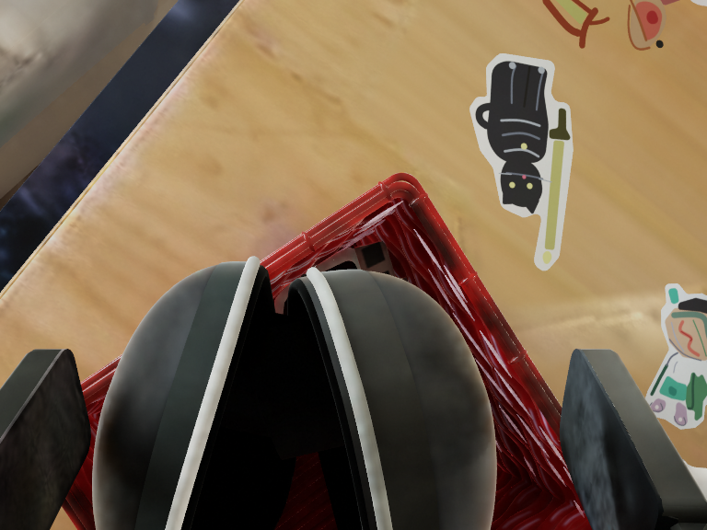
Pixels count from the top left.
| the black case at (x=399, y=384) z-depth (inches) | 4.3 |
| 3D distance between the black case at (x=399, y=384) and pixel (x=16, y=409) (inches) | 2.3 |
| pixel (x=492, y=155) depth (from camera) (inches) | 11.8 |
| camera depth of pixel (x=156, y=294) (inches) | 10.6 |
